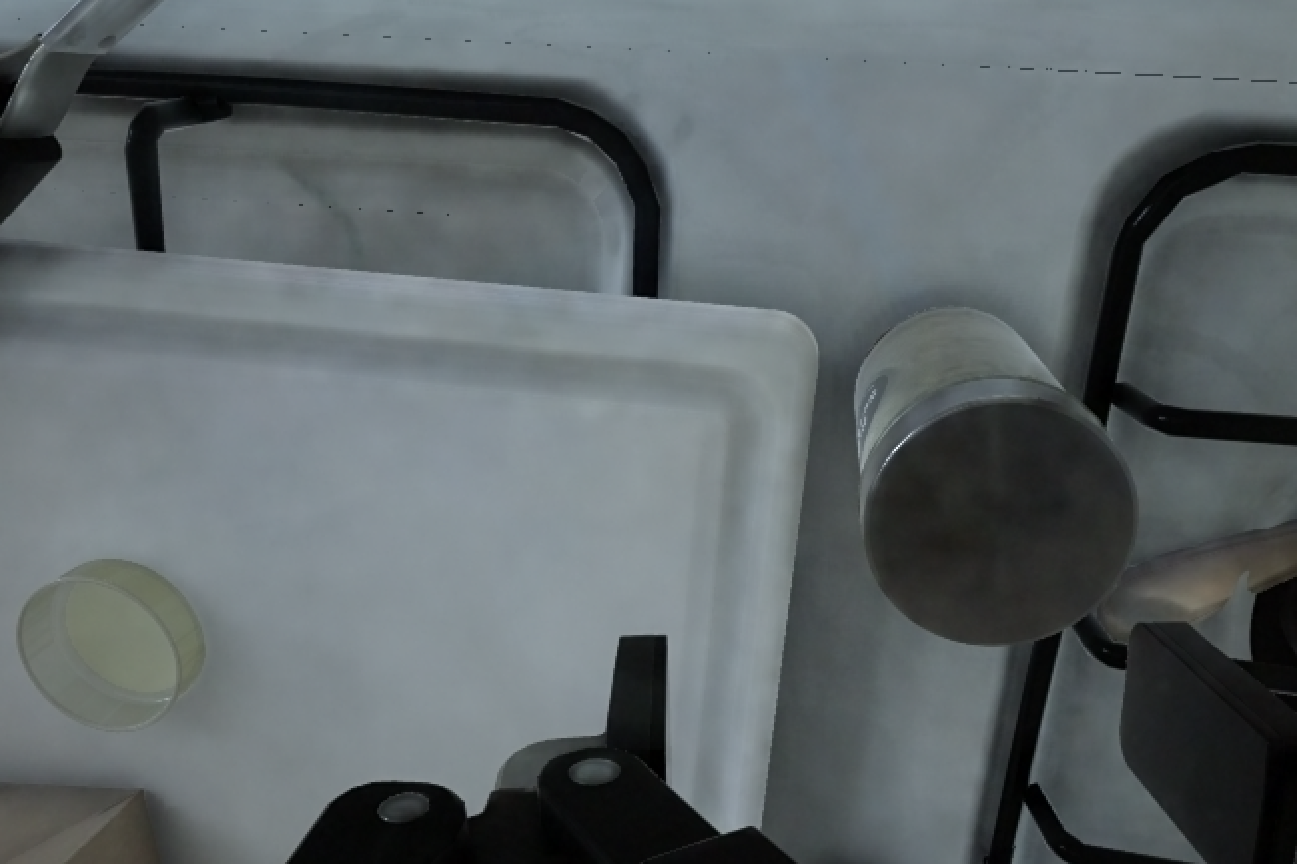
width check, the shallow translucent container at [132, 627] vs 0.02 meters: is it wider
Yes
